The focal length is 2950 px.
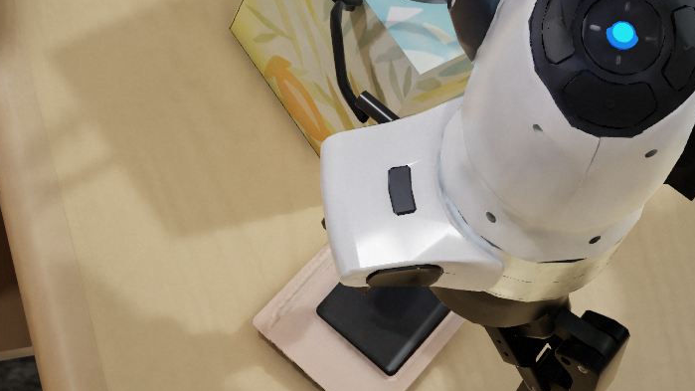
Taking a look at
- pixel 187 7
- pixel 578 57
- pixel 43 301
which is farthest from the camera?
pixel 187 7

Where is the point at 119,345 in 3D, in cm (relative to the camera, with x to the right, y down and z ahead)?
(-11.0, 7.2, 142.3)

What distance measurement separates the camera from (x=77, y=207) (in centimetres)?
145.2

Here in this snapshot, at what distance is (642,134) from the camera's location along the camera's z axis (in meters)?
1.103

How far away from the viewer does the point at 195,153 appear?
1.485 metres

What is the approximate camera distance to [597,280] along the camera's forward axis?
4.971 feet

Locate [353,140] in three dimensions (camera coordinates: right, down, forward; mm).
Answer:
(2, -23, 1233)

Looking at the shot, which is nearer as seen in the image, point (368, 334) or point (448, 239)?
point (448, 239)

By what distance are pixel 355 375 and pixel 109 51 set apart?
213 mm

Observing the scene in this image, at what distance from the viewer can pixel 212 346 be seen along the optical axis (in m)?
1.436

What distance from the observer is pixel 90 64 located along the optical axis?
1493 mm

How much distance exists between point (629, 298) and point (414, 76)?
200mm

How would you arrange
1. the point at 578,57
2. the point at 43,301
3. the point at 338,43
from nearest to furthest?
the point at 578,57 < the point at 338,43 < the point at 43,301

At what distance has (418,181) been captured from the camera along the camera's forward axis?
1.223 metres

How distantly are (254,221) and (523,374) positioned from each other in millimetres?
185

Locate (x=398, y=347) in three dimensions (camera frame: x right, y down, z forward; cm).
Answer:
(2.5, 7.5, 144.8)

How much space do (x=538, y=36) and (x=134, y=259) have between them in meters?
0.400

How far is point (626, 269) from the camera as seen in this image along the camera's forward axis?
4.998ft

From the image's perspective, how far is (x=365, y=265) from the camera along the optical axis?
3.985 feet

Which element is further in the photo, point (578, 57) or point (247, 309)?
point (247, 309)

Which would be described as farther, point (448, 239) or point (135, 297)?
point (135, 297)

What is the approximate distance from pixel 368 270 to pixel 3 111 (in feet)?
1.047

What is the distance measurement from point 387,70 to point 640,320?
0.207 meters
